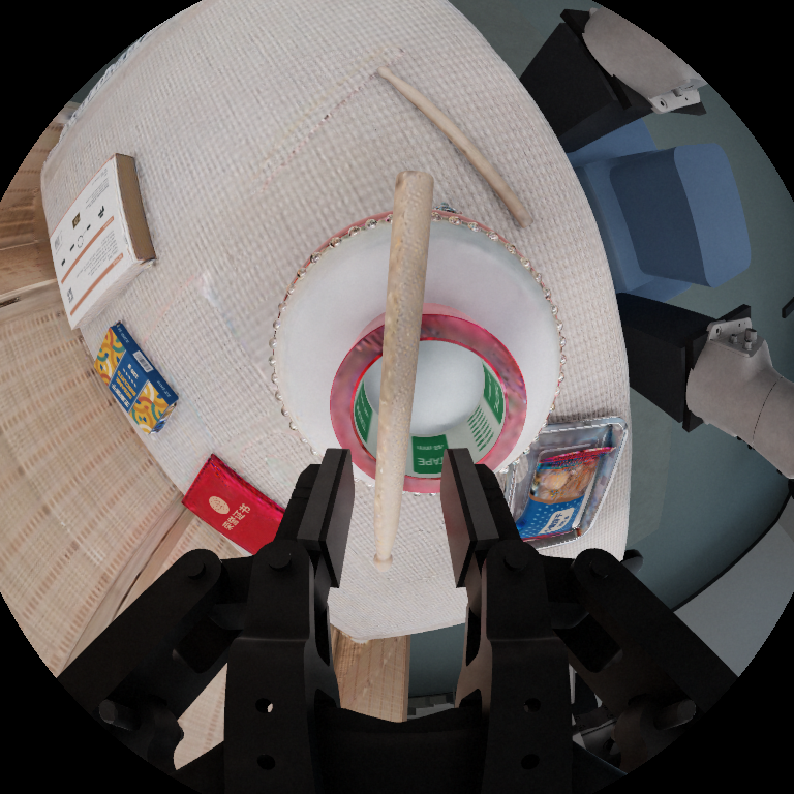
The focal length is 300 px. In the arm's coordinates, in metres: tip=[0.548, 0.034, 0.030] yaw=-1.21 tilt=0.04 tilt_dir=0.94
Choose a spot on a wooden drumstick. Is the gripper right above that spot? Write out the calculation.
Wooden drumstick: at (455, 135)
Going straight down, the gripper lands at: (399, 410)
Gap right in the image ≈ 0.051 m
Gap up in the image ≈ 0.203 m
Image right, in the arm's axes = (cos(yaw), sin(yaw)) = (cos(-1.21), sin(-1.21)) = (0.353, -0.936)
Image up, in the arm's axes = (-sin(yaw), cos(yaw)) = (0.936, 0.353)
Move = gap right × image right + gap up × image up = 0.051 × (0.353, -0.936) + 0.203 × (0.936, 0.353) = (0.208, 0.024) m
New position = tip + move = (0.548, 0.034) + (0.208, 0.024) = (0.756, 0.058) m
Distance to move = √(0.208² + 0.024²) = 0.209 m
Lined up (within 0.02 m)? 0.209 ≥ 0.02, so no
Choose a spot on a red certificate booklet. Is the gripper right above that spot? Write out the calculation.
Red certificate booklet: at (255, 515)
Going straight down, the gripper lands at: (399, 410)
Gap right in the image ≈ -0.227 m
Gap up in the image ≈ -0.281 m
Image right, in the arm's axes = (cos(yaw), sin(yaw)) = (cos(-1.21), sin(-1.21)) = (0.353, -0.936)
Image up, in the arm's axes = (-sin(yaw), cos(yaw)) = (0.936, 0.353)
Move = gap right × image right + gap up × image up = -0.227 × (0.353, -0.936) + (-0.281) × (0.936, 0.353) = (-0.343, 0.113) m
New position = tip + move = (0.548, 0.034) + (-0.343, 0.113) = (0.205, 0.147) m
Distance to move = √((-0.343)² + 0.113²) = 0.361 m
Lined up (within 0.02 m)? 0.361 ≥ 0.02, so no
